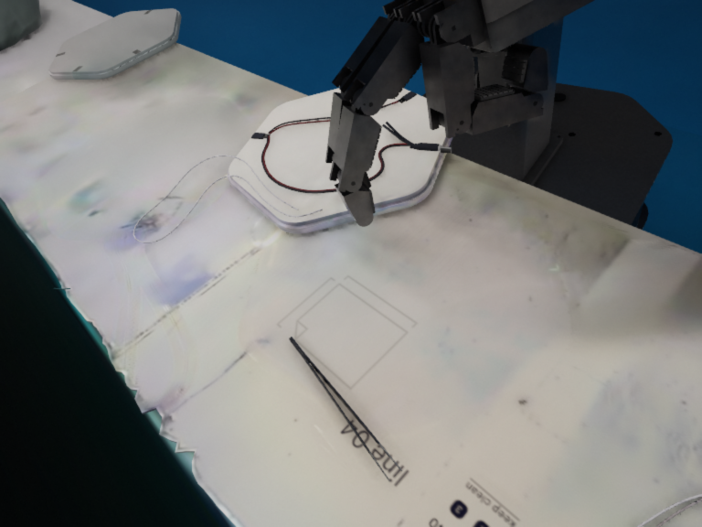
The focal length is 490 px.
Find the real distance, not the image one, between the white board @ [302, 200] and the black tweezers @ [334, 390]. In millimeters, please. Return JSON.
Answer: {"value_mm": 192}
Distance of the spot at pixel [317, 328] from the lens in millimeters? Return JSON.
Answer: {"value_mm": 370}
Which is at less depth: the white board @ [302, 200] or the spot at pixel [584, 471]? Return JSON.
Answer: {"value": "spot at pixel [584, 471]"}
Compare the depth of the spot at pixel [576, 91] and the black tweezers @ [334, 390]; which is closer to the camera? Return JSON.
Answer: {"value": "black tweezers @ [334, 390]"}
